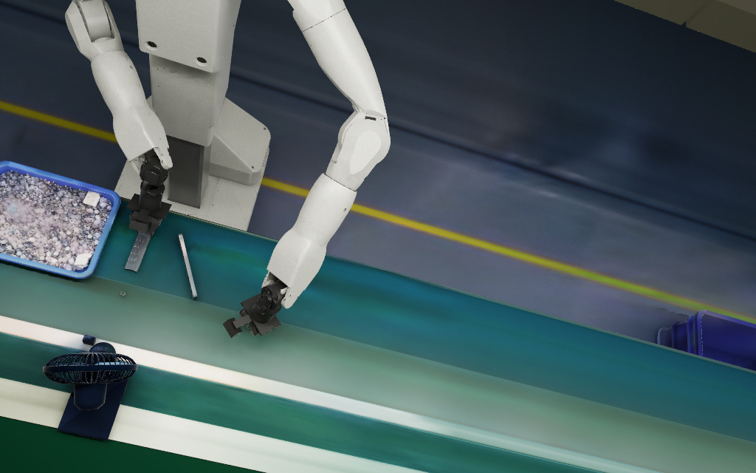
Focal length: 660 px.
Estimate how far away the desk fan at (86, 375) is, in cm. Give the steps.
Actual size: about 22.4 cm
Edge pixels: (63, 431), (101, 342)
Size in pixels = sqrt((101 - 63)^2 + (431 - 342)^2) = 97 px
Distance from the camera = focal length * actual size / size in pixels = 660 * 22.4 / 97 = 152.4 cm
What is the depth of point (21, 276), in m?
1.72
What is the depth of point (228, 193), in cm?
256.2
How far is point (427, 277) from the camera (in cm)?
292.4
